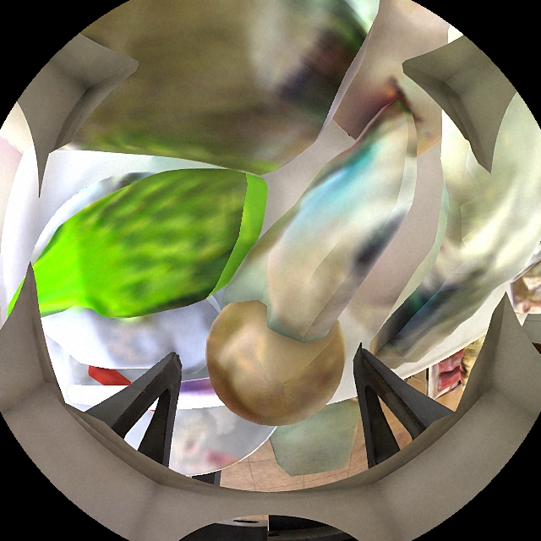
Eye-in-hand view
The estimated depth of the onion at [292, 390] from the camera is 2.5in.
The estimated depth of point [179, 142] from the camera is 2.8in.
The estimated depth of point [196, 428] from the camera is 3.9in.
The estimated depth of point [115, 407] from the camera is 1.9in.
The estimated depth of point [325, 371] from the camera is 2.7in.
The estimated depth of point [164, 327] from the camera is 3.7in.
